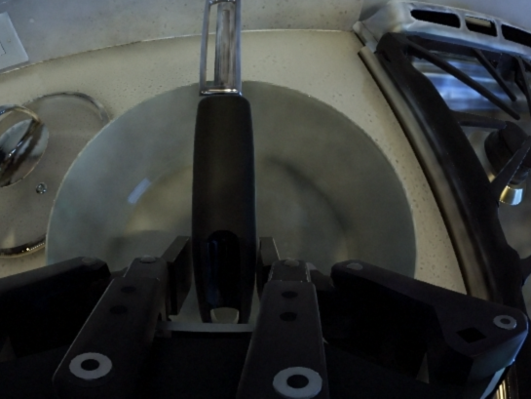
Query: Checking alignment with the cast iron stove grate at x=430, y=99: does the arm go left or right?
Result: I'd say right.
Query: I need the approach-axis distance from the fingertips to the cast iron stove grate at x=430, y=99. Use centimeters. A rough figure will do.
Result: Looks like 8 cm.
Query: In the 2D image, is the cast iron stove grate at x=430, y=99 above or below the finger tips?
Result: In the 2D image, the cast iron stove grate at x=430, y=99 is above the finger tips.
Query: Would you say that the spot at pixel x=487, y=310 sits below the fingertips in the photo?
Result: Yes.
